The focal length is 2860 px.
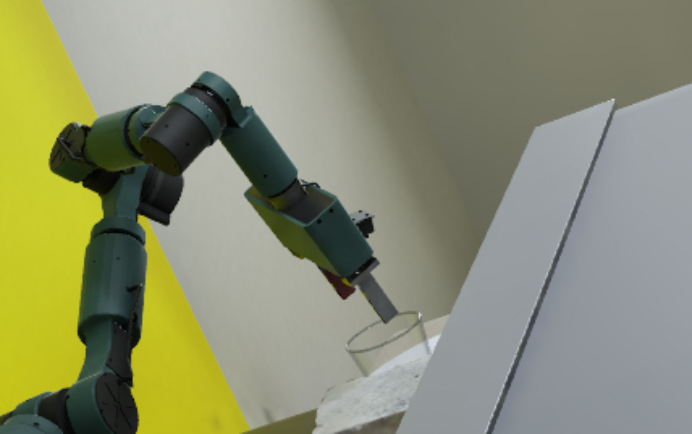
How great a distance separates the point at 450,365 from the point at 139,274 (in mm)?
1375

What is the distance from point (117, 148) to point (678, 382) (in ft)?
4.952

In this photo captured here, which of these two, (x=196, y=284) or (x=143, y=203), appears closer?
(x=143, y=203)

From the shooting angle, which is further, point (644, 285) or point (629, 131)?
point (629, 131)

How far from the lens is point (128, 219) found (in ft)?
9.825

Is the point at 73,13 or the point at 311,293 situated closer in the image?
the point at 73,13

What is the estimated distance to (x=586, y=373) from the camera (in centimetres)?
151.5

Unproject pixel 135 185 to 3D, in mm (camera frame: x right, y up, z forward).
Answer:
(-224, 34, 3042)

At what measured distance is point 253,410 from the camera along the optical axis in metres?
4.545

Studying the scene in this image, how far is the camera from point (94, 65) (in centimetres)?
442.3

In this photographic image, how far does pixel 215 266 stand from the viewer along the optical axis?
4.592 meters

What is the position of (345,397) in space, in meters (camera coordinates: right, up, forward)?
(-0.001, -0.179, 2.846)

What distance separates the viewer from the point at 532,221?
5.899 feet

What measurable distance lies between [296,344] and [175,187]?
5.691 ft

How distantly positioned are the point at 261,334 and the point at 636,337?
3.150 meters

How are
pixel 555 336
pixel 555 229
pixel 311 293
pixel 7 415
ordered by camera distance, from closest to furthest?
pixel 555 336 < pixel 555 229 < pixel 7 415 < pixel 311 293

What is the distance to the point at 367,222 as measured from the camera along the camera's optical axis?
114.44 inches

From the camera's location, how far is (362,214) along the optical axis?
2.914m

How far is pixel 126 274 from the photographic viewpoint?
9.643 ft

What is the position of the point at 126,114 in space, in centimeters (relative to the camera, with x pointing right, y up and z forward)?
(-22.1, 10.4, 288.2)

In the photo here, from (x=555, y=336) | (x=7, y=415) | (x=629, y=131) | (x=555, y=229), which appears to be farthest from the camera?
(x=7, y=415)

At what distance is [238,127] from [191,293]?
1685 mm

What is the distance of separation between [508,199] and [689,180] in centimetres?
15.5
